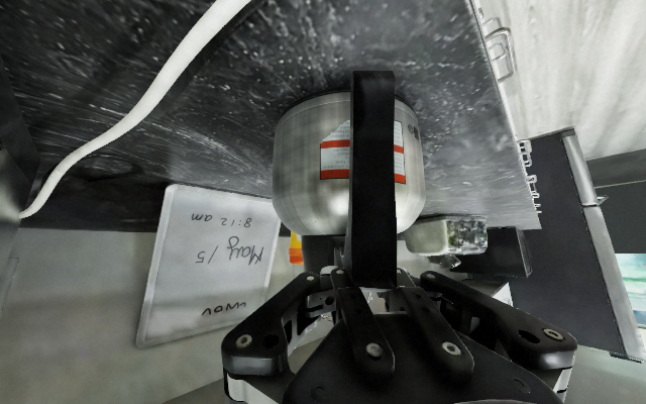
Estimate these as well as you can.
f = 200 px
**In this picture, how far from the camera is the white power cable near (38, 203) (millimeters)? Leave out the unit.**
253

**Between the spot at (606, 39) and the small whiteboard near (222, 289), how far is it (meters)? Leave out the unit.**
1.960

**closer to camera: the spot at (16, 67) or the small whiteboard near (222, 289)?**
spot at (16, 67)

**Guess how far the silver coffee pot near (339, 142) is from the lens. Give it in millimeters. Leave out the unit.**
153

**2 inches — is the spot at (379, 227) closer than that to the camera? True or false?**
False

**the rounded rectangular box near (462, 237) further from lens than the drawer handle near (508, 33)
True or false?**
True

